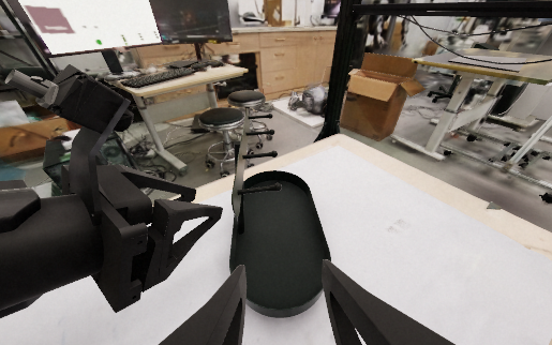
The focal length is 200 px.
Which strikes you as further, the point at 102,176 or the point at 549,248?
the point at 549,248

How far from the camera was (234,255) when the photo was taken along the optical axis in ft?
1.079

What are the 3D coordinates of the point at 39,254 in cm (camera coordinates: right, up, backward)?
(-12.3, -4.4, -10.6)

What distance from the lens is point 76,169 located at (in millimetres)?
131

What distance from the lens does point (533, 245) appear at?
1.172 feet

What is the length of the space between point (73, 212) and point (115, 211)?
0.91 inches

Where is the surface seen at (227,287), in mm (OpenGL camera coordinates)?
(-19, -45, -76)

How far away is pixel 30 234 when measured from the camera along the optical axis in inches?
4.19

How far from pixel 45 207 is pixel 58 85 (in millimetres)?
68

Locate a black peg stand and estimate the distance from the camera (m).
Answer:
[280,206], 0.423 m

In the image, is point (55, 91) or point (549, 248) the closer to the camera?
point (55, 91)

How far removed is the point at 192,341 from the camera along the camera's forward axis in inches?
1.94

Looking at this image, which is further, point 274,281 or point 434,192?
point 434,192

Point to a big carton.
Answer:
(382, 98)

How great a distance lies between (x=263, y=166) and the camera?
1.936 ft

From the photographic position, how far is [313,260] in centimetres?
32.1

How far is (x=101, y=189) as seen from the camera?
0.143 meters

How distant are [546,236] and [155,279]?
26.32 inches
